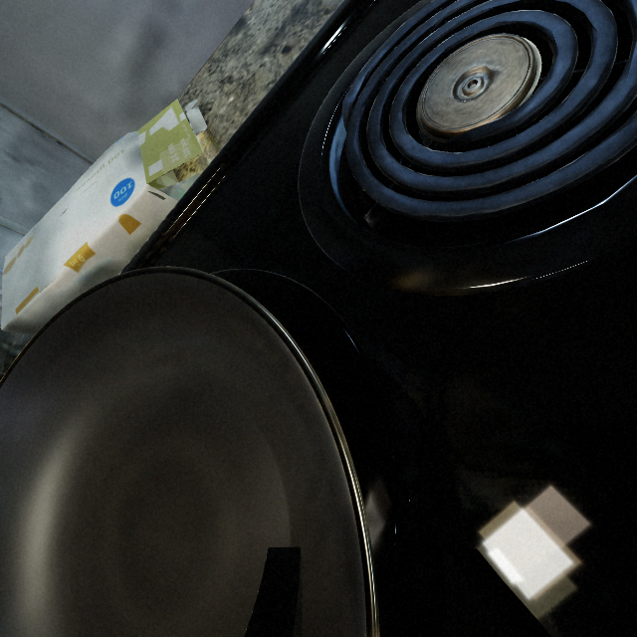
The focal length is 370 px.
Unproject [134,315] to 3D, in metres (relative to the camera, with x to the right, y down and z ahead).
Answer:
(-0.087, -0.002, 0.175)

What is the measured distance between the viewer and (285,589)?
6.5 centimetres

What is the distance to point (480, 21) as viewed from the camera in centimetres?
17.4

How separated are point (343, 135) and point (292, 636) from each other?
0.231 metres

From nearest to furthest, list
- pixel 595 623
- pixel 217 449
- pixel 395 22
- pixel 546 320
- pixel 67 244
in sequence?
pixel 595 623
pixel 546 320
pixel 217 449
pixel 395 22
pixel 67 244

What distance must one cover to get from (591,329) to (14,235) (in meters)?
1.067

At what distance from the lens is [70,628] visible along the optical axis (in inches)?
6.49

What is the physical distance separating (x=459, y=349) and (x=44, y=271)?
0.418 meters

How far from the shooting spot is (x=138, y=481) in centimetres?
17.2

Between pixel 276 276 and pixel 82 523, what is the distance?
156 mm

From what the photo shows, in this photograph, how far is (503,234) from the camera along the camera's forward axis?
181 mm

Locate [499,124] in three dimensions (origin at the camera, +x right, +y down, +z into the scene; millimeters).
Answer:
(73, -78, 149)

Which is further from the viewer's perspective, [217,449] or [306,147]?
[306,147]

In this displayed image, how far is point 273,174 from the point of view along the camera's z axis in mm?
236

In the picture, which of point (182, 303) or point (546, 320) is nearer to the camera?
point (546, 320)

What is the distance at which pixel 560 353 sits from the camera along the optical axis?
0.407 ft

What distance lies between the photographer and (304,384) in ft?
0.392
